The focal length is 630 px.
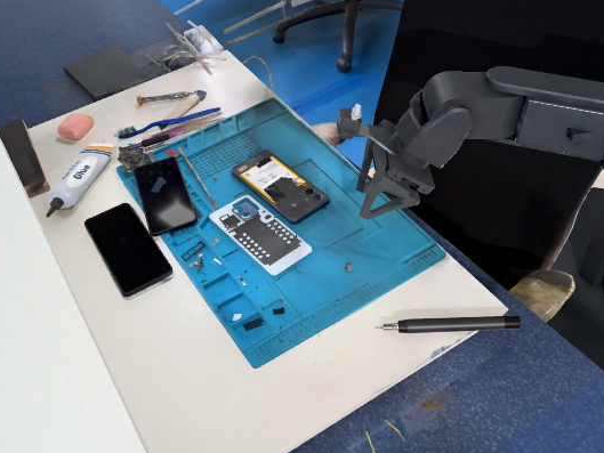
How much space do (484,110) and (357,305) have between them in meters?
0.29

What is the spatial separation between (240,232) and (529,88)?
0.44 meters

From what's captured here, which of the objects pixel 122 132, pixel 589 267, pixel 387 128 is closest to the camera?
pixel 387 128

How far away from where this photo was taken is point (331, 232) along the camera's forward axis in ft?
2.96

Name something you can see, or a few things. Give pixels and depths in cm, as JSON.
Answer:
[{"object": "pink eraser", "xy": [81, 122], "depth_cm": 111.3}, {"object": "black open phone", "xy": [294, 202], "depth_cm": 93.6}, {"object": "blue silicone mat", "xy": [378, 251], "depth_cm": 86.5}, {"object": "black electric screwdriver", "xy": [501, 323], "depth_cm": 75.2}]

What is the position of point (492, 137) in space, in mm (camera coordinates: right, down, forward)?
(225, -105, 739)

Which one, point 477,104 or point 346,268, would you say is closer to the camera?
point 477,104

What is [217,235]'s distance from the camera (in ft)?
3.01

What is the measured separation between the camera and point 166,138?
1085 millimetres

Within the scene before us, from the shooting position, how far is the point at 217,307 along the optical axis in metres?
0.82

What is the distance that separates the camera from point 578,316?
157.1 centimetres

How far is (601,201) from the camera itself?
184.1 centimetres

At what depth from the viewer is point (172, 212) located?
936 mm

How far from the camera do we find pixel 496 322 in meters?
0.75

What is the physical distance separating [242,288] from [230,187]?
0.21m

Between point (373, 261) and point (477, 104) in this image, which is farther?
point (373, 261)

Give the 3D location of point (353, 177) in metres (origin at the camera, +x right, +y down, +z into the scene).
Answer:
(0.080, -0.076, 0.976)

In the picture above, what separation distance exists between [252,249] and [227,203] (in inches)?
4.36
